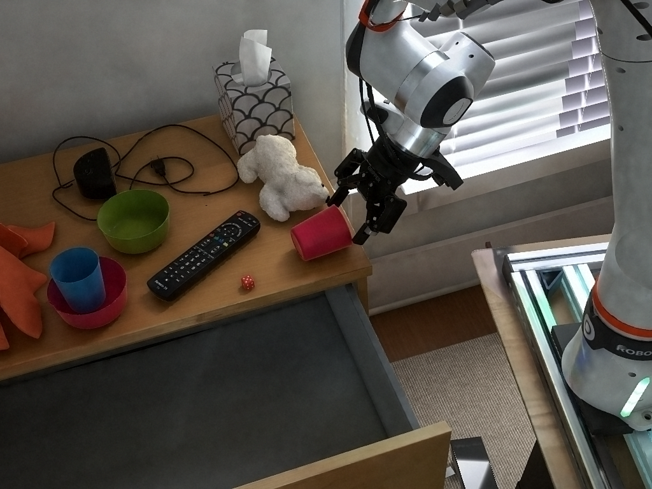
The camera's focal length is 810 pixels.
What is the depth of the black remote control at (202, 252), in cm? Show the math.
Physical size ~ 5.2 cm
Opposite edges: (195, 243), (214, 268)
Apparent size = sqrt((214 - 195)**2 + (268 - 243)**2) = 31 px
Depth = focal length * physical size / apparent size = 810 * 5.2 / 31 = 135.9 cm
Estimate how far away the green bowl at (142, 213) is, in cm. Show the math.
Physical size ~ 11.9 cm
Opposite edges: (96, 221), (169, 221)
Apparent size = 169 - 96 = 73 px
Depth = focal length * physical size / apparent size = 810 * 11.9 / 73 = 132.0 cm
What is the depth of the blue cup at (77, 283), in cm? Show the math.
Physical size ~ 10.0 cm
Opposite edges: (70, 248), (83, 313)
Apparent size = sqrt((83 - 70)**2 + (313 - 248)**2) = 66 px
Depth = focal length * physical size / apparent size = 810 * 10.0 / 66 = 122.7 cm
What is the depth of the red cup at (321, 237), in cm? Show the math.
Physical size ~ 6.5 cm
Opposite edges: (312, 215), (328, 253)
Apparent size = sqrt((328 - 312)**2 + (253 - 215)**2) = 41 px
Depth = focal length * physical size / apparent size = 810 * 6.5 / 41 = 128.4 cm
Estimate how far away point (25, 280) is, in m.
1.256
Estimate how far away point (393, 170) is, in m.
1.218
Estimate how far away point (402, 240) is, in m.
2.091
